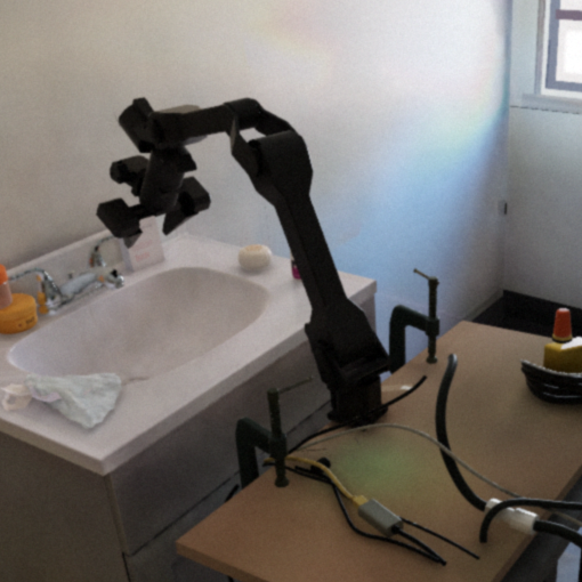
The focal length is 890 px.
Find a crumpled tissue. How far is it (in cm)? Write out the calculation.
Position in the image: (81, 391)
Endpoints: (2, 402), (115, 400)
Size in the image = √((115 - 2)² + (402 - 400)²) = 113 px
True size ≈ 16.1 cm
Distance from the camera = focal length × true size / size in the image = 890 × 16.1 / 113 = 126.8 cm
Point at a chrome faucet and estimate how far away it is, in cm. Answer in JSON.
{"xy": [82, 289], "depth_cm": 144.8}
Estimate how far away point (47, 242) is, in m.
1.499
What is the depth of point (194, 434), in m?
1.227
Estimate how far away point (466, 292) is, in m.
2.910
